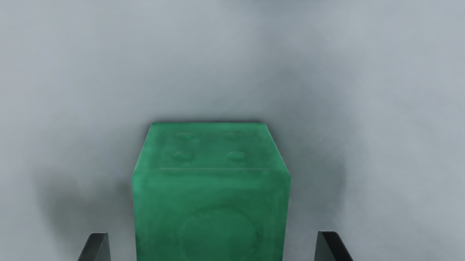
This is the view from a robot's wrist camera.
The planar move that aligns the end effector with pixel (201, 82) is 0.4 centimetres left and 5.1 centimetres up.
Pointing the fingers straight at pixel (110, 145) calls for a shift of 4.9 centimetres left and 2.0 centimetres up.
For the jaws to reach pixel (170, 115), they need to travel 1.9 centimetres left, 3.6 centimetres up and 4.3 centimetres forward.
Looking down the gripper's axis, the fingertips are behind pixel (201, 82) by 4.3 centimetres.
